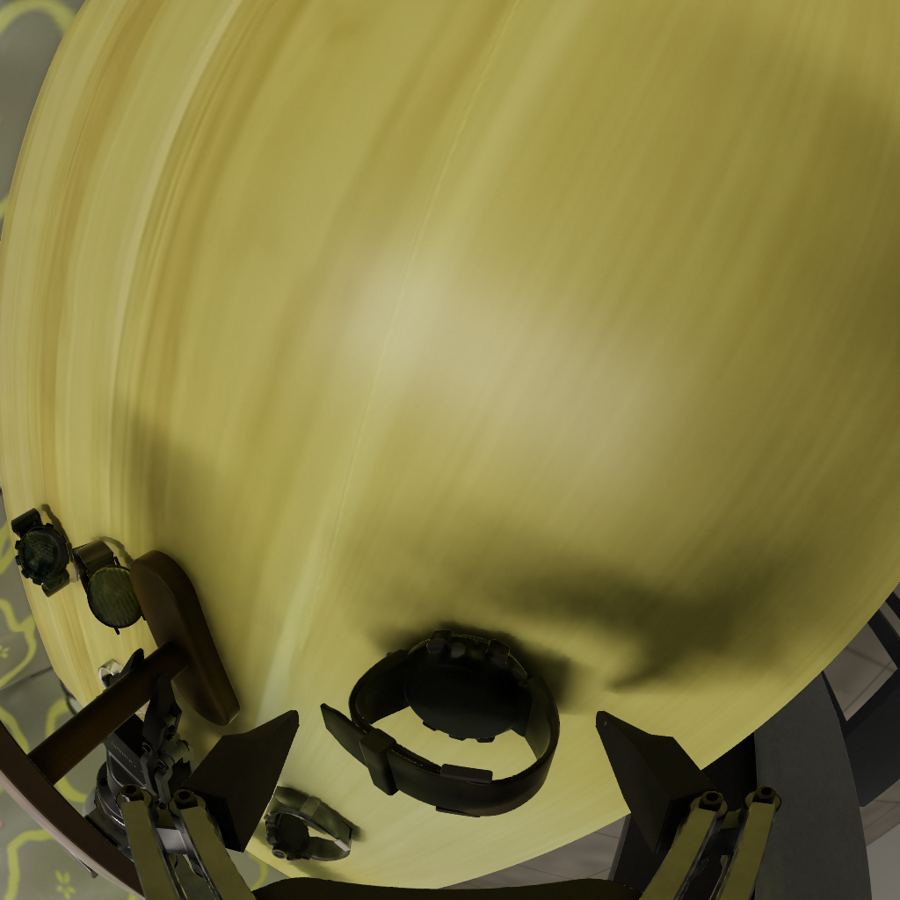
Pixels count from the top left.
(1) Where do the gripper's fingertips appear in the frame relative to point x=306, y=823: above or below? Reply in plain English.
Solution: In the frame, the gripper's fingertips are above point x=306, y=823.
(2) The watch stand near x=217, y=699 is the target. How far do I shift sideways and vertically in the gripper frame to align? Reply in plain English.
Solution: To center the watch stand near x=217, y=699 on the tool axis, the gripper moves 0.135 m left and 0.046 m down.
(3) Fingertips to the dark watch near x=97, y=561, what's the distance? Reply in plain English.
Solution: The separation between the fingertips and the dark watch near x=97, y=561 measures 0.221 m.
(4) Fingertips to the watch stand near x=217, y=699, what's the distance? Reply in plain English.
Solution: The separation between the fingertips and the watch stand near x=217, y=699 measures 0.159 m.
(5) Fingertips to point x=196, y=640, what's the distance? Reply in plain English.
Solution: The separation between the fingertips and point x=196, y=640 measures 0.146 m.
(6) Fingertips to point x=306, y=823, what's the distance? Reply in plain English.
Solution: The separation between the fingertips and point x=306, y=823 measures 0.289 m.
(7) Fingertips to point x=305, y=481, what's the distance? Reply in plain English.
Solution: The separation between the fingertips and point x=305, y=481 measures 0.099 m.
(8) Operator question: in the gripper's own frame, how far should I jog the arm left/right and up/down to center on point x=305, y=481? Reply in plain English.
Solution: To center point x=305, y=481 on the tool axis, the gripper moves 0.052 m left and 0.084 m up.
